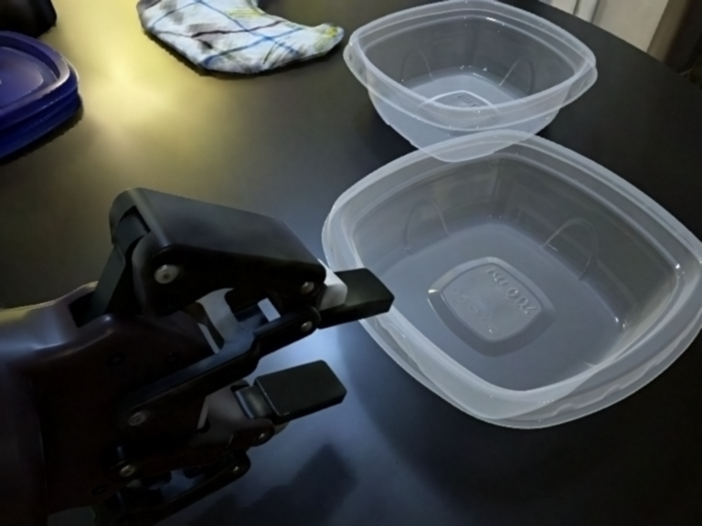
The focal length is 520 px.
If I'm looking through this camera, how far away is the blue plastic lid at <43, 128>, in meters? 0.433
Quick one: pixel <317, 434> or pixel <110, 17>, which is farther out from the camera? pixel <110, 17>
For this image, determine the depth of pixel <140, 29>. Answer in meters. 0.571
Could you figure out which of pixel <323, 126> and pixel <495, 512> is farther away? pixel <323, 126>
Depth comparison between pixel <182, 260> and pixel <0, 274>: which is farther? pixel <0, 274>
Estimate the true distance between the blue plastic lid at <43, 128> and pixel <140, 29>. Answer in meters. 0.202
